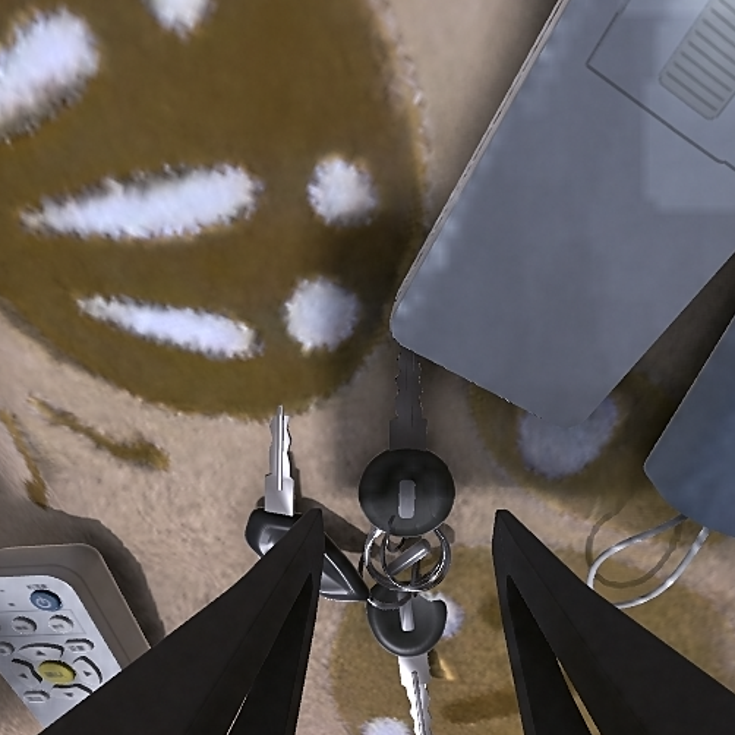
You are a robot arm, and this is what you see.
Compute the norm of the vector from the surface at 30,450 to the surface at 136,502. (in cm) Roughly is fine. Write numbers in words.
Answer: Three centimetres
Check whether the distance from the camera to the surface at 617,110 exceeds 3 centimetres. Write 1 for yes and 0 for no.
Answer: 1
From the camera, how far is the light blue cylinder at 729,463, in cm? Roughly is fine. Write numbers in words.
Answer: Eight centimetres
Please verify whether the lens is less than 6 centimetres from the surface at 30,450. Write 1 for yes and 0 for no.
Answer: 0
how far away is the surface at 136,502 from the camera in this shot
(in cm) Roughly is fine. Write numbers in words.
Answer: Thirteen centimetres
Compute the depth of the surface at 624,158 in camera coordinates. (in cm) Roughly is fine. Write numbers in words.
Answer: Six centimetres
